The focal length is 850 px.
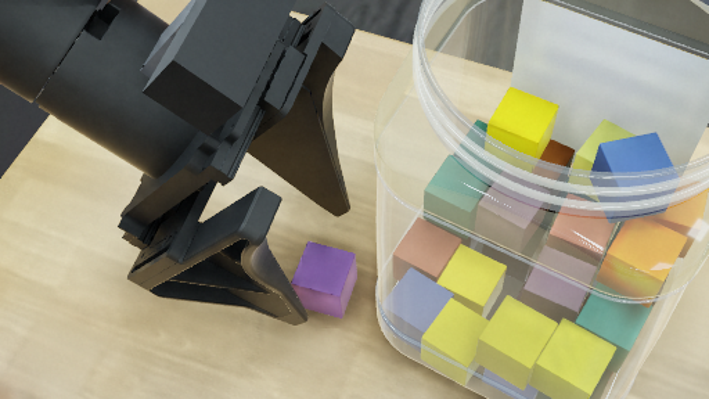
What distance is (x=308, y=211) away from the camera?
0.470 metres

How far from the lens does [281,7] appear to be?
279 mm

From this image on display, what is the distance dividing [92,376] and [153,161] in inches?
5.55

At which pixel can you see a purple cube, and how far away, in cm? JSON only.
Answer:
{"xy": [334, 277], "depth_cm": 41.8}

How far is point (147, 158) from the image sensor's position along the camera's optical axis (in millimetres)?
339

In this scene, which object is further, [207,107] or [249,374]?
[249,374]

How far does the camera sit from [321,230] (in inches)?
18.24

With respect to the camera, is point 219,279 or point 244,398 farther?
point 244,398

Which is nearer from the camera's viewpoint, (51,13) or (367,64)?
(51,13)

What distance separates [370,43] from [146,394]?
25.3cm

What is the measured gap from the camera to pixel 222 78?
0.258 meters

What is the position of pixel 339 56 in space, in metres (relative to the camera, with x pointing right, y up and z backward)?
(-0.006, 0.059, -0.351)

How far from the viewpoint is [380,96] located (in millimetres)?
513

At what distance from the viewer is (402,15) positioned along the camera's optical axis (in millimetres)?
1572

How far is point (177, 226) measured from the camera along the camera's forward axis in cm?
36.1

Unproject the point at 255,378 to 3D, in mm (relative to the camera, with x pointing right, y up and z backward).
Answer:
(-48, -88, -418)

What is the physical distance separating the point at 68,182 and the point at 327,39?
21.3 cm

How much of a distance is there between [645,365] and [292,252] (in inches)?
7.34
